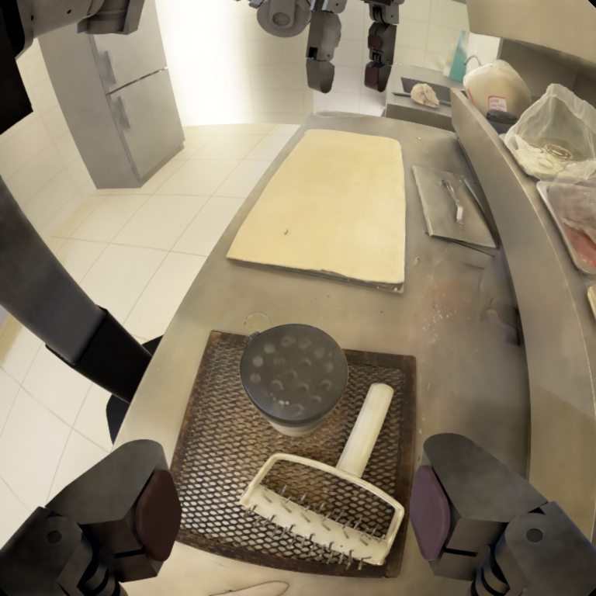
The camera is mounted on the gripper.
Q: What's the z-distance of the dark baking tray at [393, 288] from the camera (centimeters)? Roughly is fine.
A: about 36 centimeters
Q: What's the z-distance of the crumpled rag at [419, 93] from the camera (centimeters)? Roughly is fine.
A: about 88 centimeters
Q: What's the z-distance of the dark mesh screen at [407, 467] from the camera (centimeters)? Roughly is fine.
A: about 23 centimeters
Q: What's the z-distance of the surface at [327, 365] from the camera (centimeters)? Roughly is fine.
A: about 20 centimeters
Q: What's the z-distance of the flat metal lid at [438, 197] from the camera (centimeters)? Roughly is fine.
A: about 48 centimeters
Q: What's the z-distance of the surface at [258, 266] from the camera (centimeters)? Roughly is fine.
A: about 39 centimeters
